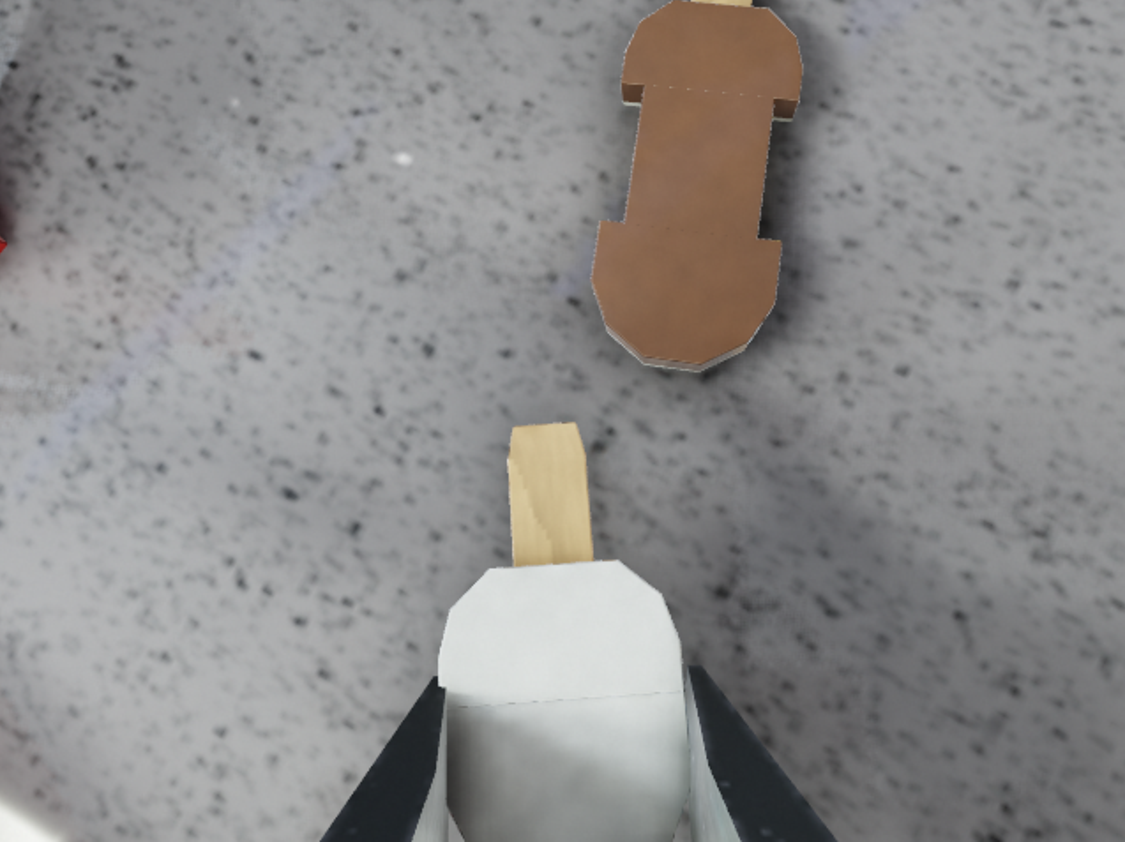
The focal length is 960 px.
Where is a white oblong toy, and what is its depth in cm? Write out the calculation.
Position in the image: (550, 740)
Edge pixels: (441, 642), (676, 628)
Span in the image = √((676 − 441)² + (642 − 628)²) = 235 px
Real span ≈ 2.5 cm
Distance = focal length × real span / span in the image = 960 × 2.5 / 235 = 10.2 cm
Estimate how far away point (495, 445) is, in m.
0.142
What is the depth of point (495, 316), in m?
0.146
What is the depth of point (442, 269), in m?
0.148
